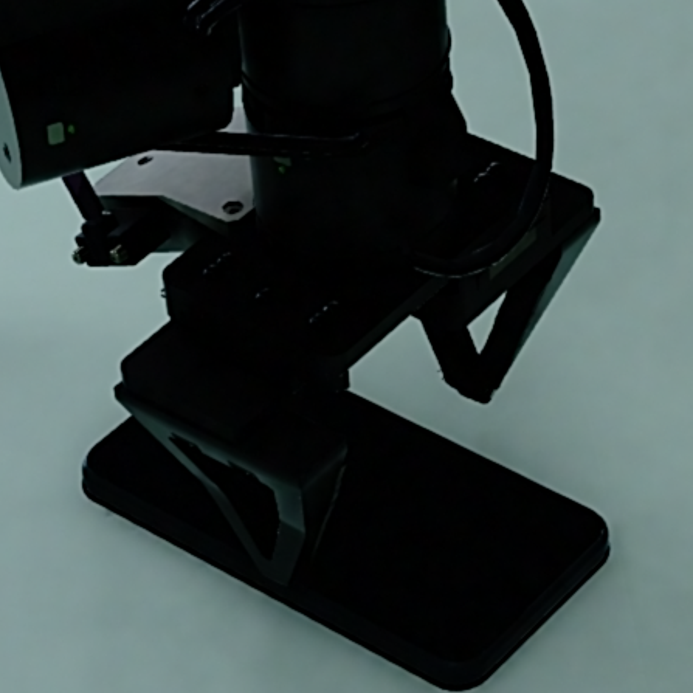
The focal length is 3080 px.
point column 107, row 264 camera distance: 0.905 m
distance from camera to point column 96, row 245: 0.903 m
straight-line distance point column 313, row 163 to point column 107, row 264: 0.107 m
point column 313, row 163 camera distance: 0.822 m
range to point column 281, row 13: 0.793 m
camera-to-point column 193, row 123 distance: 0.792 m
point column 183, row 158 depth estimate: 0.902 m
